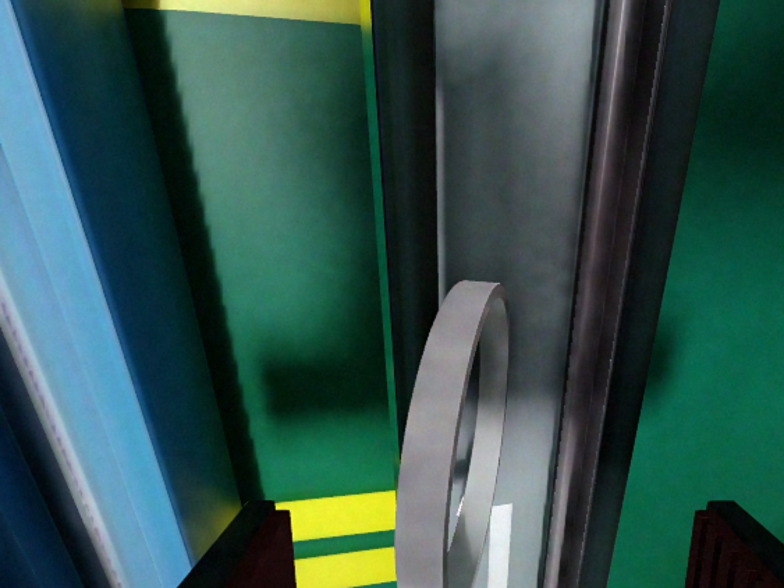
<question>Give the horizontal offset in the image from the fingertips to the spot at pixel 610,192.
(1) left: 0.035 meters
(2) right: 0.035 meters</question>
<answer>(2)</answer>
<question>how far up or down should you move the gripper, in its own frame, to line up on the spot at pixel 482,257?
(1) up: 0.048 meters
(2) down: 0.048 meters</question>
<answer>(1)</answer>
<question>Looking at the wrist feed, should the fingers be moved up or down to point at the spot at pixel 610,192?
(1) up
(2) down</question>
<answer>(1)</answer>
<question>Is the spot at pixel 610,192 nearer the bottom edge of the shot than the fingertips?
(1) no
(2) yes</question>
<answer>(1)</answer>
